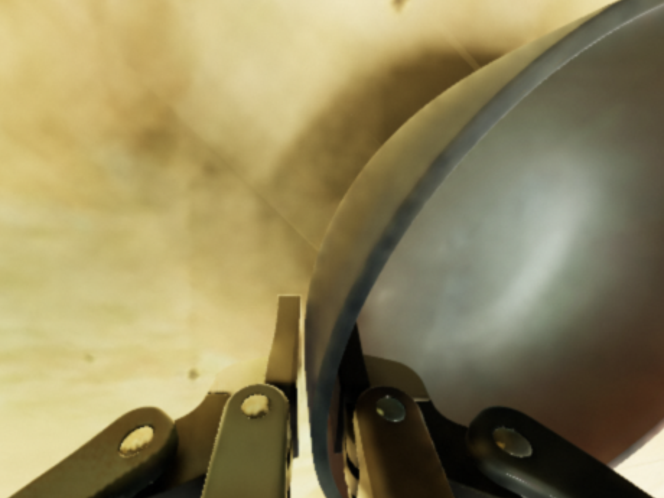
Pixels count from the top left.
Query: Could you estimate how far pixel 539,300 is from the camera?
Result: 17.2 centimeters, roughly.
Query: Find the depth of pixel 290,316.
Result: Its depth is about 8.8 centimeters.
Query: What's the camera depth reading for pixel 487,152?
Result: It's roughly 13.1 centimeters from the lens.
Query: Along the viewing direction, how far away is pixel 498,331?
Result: Maybe 17.4 centimeters.
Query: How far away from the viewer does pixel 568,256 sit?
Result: Its depth is about 16.5 centimeters.
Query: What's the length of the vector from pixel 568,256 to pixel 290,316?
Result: Just about 14.2 centimeters.
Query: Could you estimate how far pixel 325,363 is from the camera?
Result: Close to 6.2 centimeters.
